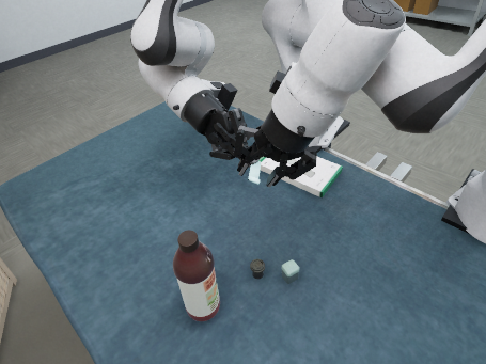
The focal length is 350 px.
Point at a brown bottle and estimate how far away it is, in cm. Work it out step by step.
Position in the image: (199, 269)
Opposite edges: (179, 287), (215, 277)
Size in pixels = sqrt((215 - 179)^2 + (287 - 277)^2) = 37 px
Physical size: about 5.9 cm
Distance from the camera = focal length * physical size / size in pixels = 350 * 5.9 / 37 = 55.8 cm
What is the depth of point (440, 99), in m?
0.389
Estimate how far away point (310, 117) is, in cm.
43.8
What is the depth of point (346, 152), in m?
2.096
